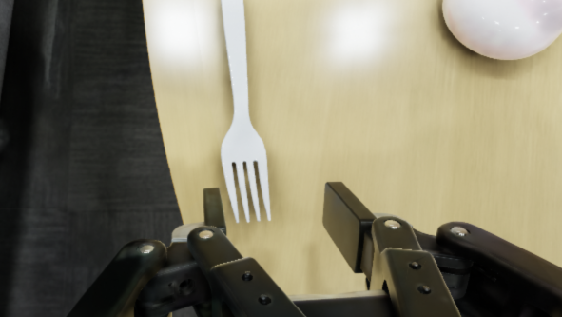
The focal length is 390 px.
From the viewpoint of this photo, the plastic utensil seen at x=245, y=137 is 218mm away.
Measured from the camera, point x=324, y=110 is 235mm away.
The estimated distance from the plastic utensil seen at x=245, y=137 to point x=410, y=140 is 97mm.
